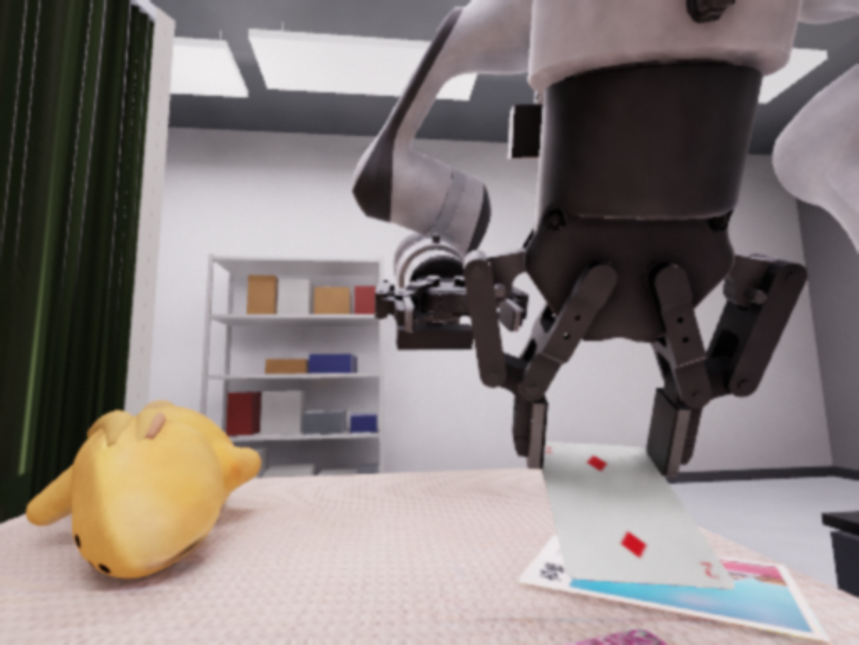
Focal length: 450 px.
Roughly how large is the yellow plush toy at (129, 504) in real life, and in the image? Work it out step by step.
True size ≈ 13.5 cm
Endpoints: (85, 559), (202, 415)
Size in the image = sqrt((202 - 85)^2 + (559 - 415)^2) = 186 px
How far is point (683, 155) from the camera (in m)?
0.145
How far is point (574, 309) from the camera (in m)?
0.185
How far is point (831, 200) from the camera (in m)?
0.383
